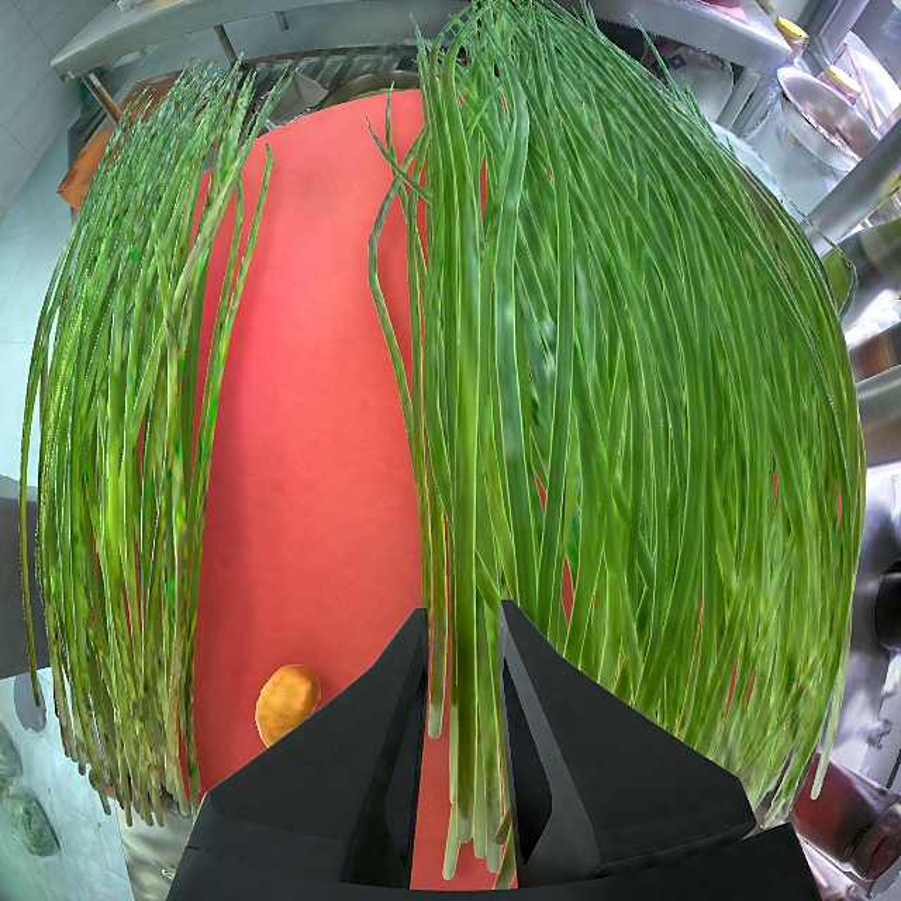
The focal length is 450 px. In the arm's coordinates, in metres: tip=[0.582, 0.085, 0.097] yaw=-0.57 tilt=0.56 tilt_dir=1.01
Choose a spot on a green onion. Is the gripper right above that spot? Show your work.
Green onion: pixel (462, 492)
Going straight down, the gripper lands at: (463, 618)
Gap right in the picture ≈ 0.000 m
Gap up in the picture ≈ 0.034 m
Picture right, in the arm's axes = (cos(yaw), sin(yaw)) = (cos(-0.57), sin(-0.57)) = (0.842, -0.540)
Picture up, in the arm's axes = (-sin(yaw), cos(yaw)) = (0.540, 0.842)
Move = gap right × picture right + gap up × picture up = 0.000 × (0.842, -0.540) + 0.034 × (0.540, 0.842) = (0.018, 0.029) m
Goal = tip + move = (0.582, 0.085) + (0.018, 0.029) = (0.600, 0.114) m
Distance to move = √(0.018² + 0.029²) = 0.034 m
Lined up (within 0.02 m)? 0.034 ≥ 0.02, so no
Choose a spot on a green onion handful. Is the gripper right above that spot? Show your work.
Green onion handful: pixel (121, 494)
Going straight down, the gripper lands at: (463, 618)
Gap right in the picture ≈ -0.125 m
Gap up in the picture ≈ 0.032 m
Picture right, in the arm's axes = (cos(yaw), sin(yaw)) = (cos(-0.57), sin(-0.57)) = (0.842, -0.540)
Picture up, in the arm's axes = (-sin(yaw), cos(yaw)) = (0.540, 0.842)
Move = gap right × picture right + gap up × picture up = -0.125 × (0.842, -0.540) + 0.032 × (0.540, 0.842) = (-0.088, 0.094) m
Goal = tip + move = (0.582, 0.085) + (-0.088, 0.094) = (0.494, 0.179) m
Distance to move = √((-0.088)² + 0.094²) = 0.129 m
Lined up (within 0.02 m)? 0.129 ≥ 0.02, so no
